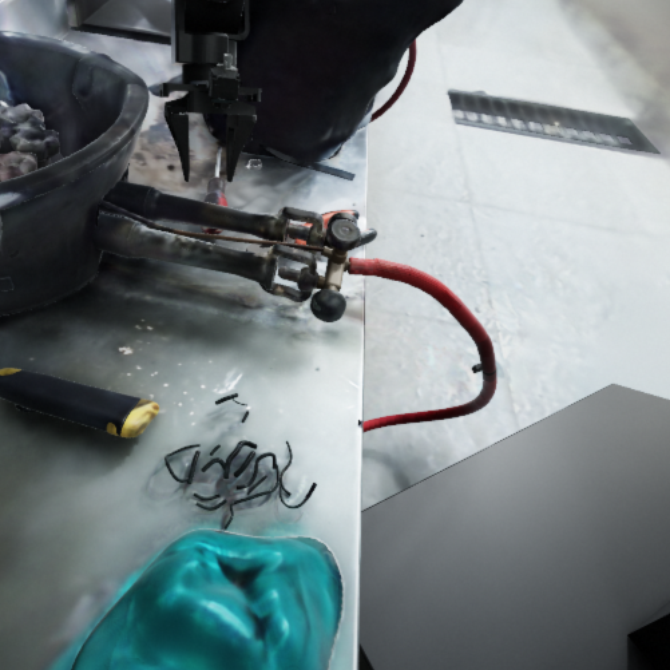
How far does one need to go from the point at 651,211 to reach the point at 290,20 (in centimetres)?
146.4

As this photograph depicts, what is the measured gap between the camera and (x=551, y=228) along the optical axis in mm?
1602

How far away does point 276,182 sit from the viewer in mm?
728

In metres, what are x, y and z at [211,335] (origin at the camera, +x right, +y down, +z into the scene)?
(-0.125, -0.005, 0.532)

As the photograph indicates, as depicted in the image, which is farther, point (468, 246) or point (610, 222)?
point (610, 222)

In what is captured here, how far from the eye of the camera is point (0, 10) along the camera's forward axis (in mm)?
723

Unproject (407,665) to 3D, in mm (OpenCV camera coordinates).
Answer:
(64, 316, 578)

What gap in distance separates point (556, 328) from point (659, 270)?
1.467 feet

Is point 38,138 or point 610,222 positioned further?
point 610,222

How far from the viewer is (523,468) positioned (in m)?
0.755

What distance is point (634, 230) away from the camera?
166.6 centimetres

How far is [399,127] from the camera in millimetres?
1873

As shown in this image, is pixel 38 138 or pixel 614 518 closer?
pixel 38 138

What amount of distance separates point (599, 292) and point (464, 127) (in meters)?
0.839

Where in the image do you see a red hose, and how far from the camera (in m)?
[441, 296], 0.581 m

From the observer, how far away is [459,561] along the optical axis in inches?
25.88

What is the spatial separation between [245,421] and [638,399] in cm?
65.5

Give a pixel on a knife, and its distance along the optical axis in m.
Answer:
(66, 399), 0.418 m

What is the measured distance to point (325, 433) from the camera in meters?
0.486
